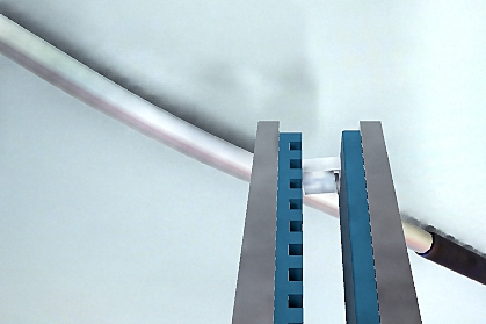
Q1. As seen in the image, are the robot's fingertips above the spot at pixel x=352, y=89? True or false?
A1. False

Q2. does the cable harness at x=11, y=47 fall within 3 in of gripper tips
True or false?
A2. True

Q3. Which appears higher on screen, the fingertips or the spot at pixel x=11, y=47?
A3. The spot at pixel x=11, y=47

